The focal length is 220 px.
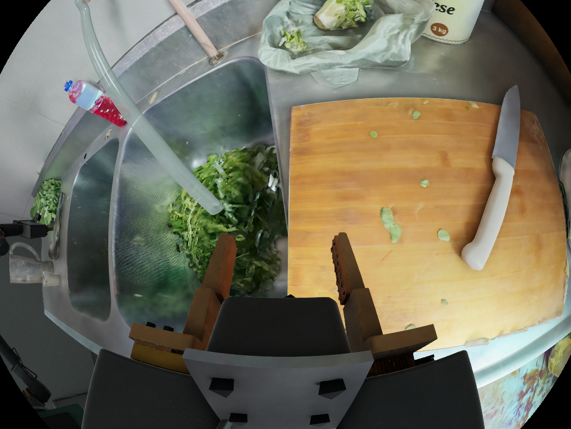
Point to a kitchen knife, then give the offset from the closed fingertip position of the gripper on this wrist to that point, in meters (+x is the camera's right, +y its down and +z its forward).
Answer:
(482,245), offset (0.191, 0.015, 0.034)

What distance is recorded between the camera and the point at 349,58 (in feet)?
0.798

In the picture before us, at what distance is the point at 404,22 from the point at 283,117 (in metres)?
0.227

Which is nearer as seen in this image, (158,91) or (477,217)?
(477,217)

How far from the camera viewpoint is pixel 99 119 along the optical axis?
1.502 ft

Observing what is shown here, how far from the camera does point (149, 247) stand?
1.554ft

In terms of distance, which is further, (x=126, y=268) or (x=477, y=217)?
(x=126, y=268)

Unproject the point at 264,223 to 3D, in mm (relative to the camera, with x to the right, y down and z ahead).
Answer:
(-56, 23, 582)

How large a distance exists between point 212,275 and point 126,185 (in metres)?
0.505

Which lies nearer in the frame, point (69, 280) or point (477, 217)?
point (477, 217)

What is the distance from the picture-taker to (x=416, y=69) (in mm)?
238

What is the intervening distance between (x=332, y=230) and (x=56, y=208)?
1152 mm

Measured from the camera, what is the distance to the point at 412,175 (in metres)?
0.203

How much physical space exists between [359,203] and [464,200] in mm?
122

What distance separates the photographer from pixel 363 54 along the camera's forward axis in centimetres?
23.0

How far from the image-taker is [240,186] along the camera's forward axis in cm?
56.0

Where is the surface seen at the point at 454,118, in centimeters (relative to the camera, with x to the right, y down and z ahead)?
(20.7, -11.8, 19.4)

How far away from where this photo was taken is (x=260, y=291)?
54.2cm
